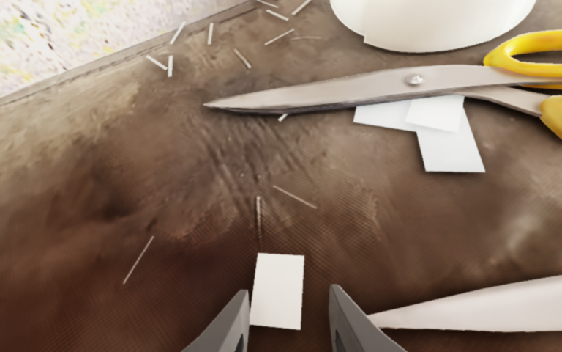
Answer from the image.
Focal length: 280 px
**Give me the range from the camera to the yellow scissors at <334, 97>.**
167 mm

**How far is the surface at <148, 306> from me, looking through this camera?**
131 mm

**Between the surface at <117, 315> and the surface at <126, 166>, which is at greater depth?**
the surface at <126, 166>

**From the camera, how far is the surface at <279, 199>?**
148 mm

